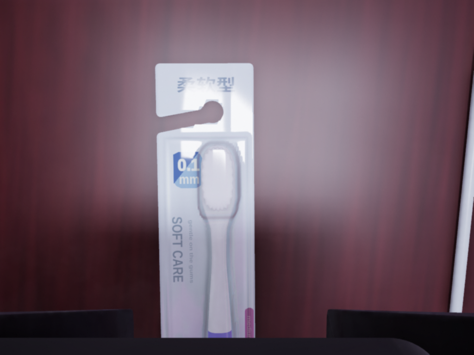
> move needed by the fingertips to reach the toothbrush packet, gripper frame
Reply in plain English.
1.4 cm to the left, 3.0 cm up and 6.5 cm forward, relative to the hand.
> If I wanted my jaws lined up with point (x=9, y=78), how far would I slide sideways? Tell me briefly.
Should be 9.1 cm to the left.
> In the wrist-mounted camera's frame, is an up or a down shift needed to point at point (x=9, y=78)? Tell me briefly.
Up, toward point (x=9, y=78).
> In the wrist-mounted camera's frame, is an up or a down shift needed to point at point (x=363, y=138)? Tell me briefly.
Direction: up.
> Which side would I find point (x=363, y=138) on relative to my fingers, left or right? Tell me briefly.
Right, I think.
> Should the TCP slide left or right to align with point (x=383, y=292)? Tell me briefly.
Looks like right.
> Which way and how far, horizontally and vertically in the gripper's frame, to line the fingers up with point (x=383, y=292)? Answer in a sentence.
The alignment correction needed for point (x=383, y=292) in the gripper frame is 6.5 cm to the right and 1.5 cm down.
